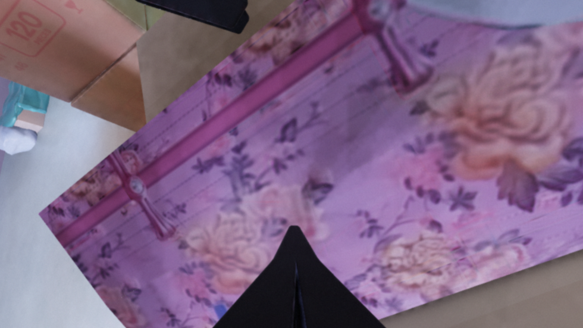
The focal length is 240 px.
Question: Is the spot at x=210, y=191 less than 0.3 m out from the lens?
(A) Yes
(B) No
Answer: A

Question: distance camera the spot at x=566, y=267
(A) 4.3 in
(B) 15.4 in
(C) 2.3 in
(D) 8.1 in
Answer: A

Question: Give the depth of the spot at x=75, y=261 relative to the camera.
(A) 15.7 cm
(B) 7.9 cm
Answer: A

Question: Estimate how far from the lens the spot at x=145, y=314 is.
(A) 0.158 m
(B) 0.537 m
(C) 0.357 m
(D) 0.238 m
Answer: A

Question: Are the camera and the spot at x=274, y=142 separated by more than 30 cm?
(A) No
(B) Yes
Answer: A

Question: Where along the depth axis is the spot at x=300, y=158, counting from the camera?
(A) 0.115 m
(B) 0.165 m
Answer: A

